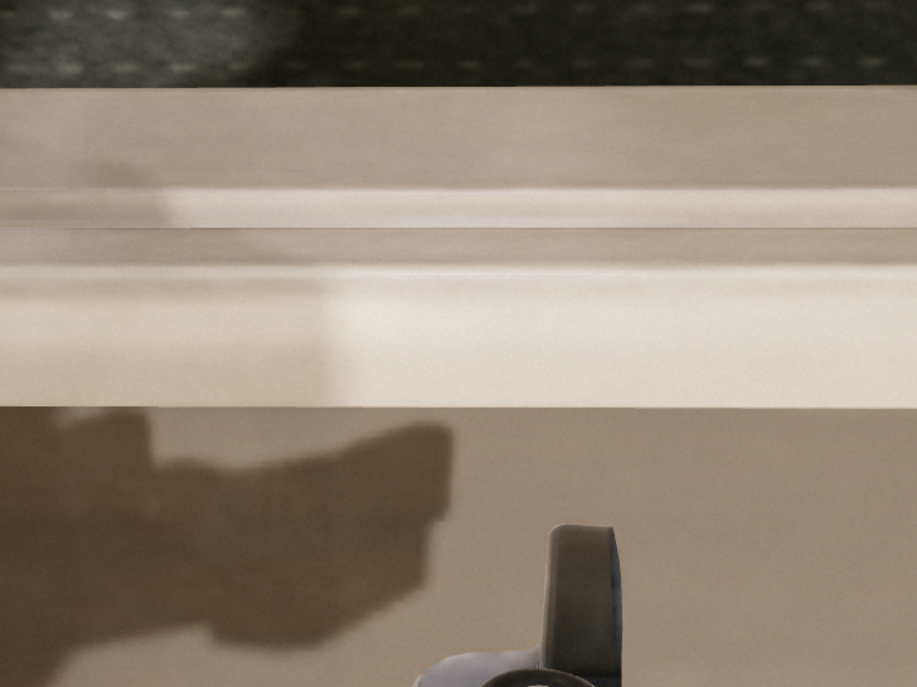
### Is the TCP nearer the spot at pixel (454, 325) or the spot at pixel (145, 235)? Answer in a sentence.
Of the spot at pixel (145, 235) and the spot at pixel (454, 325), the fingertips are closer to the spot at pixel (454, 325).

